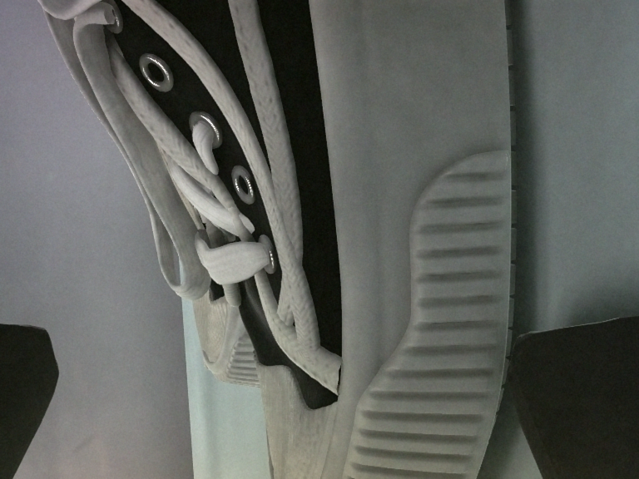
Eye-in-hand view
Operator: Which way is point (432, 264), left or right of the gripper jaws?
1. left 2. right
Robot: 2. right
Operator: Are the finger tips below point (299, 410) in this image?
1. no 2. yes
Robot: 1. no
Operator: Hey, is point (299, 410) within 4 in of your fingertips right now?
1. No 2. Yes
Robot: 2. Yes
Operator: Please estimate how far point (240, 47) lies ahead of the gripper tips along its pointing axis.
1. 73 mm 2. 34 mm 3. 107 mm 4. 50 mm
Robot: 2. 34 mm
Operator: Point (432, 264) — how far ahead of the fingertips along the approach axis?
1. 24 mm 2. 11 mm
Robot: 2. 11 mm
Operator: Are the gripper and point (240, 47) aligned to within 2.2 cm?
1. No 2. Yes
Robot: 1. No
